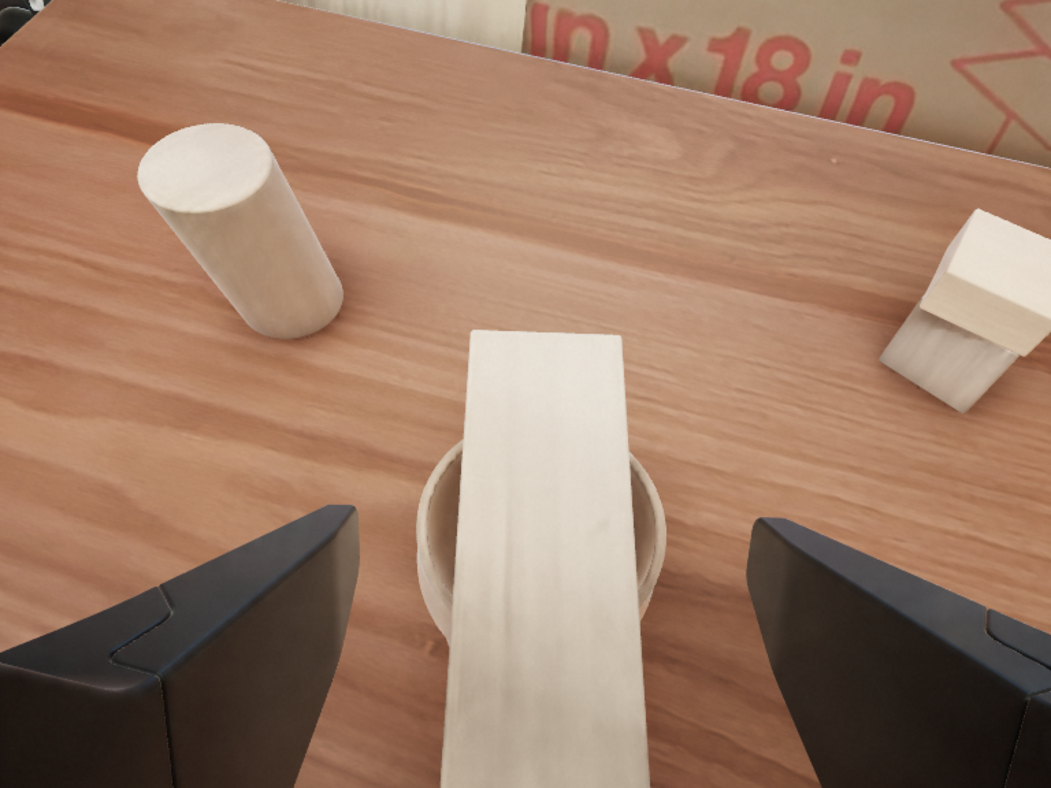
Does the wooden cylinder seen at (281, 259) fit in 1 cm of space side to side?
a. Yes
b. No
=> b
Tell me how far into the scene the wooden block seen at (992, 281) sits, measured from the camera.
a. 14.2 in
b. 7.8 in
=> b
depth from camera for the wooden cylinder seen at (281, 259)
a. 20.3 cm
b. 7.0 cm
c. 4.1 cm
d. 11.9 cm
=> a
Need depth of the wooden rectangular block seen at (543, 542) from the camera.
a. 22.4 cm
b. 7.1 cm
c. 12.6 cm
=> c
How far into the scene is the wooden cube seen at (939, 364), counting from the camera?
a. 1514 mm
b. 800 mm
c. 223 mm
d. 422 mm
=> c
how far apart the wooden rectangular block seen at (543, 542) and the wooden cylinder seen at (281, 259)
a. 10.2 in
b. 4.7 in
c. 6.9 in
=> b
